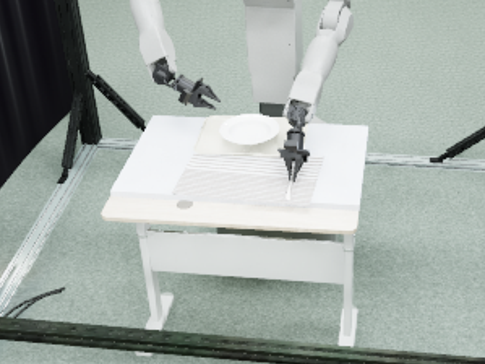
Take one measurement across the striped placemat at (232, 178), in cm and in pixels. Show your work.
Physical size ≈ 44.5 cm
Edge pixels: (180, 178), (316, 180)
Size in pixels = sqrt((316 - 180)^2 + (180 - 178)^2) = 136 px
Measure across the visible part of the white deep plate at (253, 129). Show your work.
Physical size ≈ 20.8 cm
Edge pixels: (219, 129), (278, 129)
Size in pixels = 278 - 219 = 59 px
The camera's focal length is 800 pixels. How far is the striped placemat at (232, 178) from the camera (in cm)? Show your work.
Depth = focal length * physical size / size in pixels = 800 * 44.5 / 136 = 261.8 cm
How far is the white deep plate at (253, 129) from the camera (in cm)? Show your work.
Depth = focal length * physical size / size in pixels = 800 * 20.8 / 59 = 282.0 cm
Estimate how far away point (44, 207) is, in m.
3.617
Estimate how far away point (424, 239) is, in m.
3.473
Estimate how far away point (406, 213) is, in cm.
363.1
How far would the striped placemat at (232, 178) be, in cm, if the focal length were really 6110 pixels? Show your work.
Depth = focal length * physical size / size in pixels = 6110 * 44.5 / 136 = 1999.2 cm
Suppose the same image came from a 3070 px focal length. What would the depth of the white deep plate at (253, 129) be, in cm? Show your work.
Depth = focal length * physical size / size in pixels = 3070 * 20.8 / 59 = 1082.3 cm
